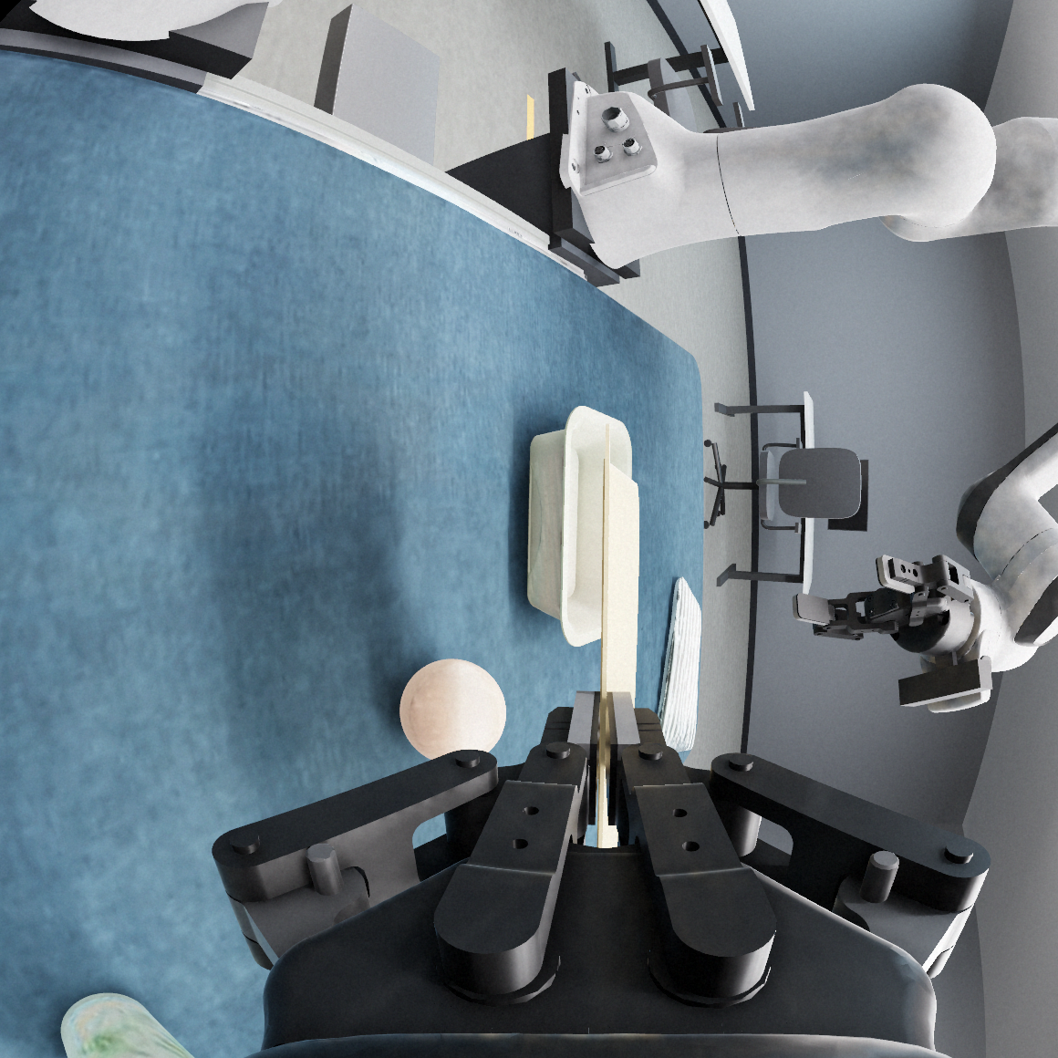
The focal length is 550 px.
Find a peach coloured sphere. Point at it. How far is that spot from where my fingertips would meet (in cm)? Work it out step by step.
Where the fingertips would meet: pixel (602, 732), depth ≈ 14.7 cm
Peach coloured sphere: pixel (476, 701), depth ≈ 29.2 cm
Forward = object depth - fingertip depth = 29.2 - 14.7 = 14.5 cm
Right of the fingertips ≈ -6.3 cm
Down from the fingertips ≈ 2.9 cm
Distance = sqrt(forward^2 + right^2 + down^2) = sqrt(14.5^2 + (-6.3)^2 + 2.9^2) = 16.1 cm
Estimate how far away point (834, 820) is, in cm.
7.9
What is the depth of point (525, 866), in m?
0.065
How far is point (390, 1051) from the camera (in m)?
0.021
